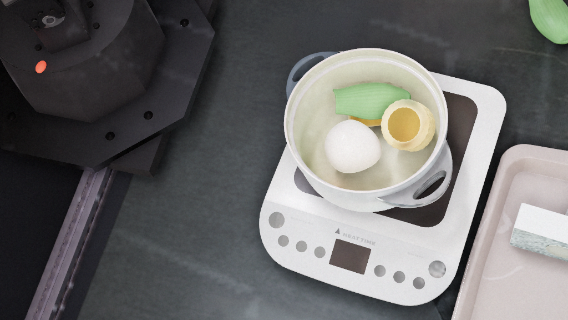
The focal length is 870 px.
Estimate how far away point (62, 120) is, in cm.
72.7
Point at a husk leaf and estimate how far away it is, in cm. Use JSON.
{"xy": [367, 100], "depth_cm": 65.1}
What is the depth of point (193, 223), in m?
0.707
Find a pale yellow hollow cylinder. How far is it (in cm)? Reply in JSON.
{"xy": [409, 119], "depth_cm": 62.4}
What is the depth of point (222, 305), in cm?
67.3
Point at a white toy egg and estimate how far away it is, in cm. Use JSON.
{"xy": [348, 149], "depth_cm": 62.6}
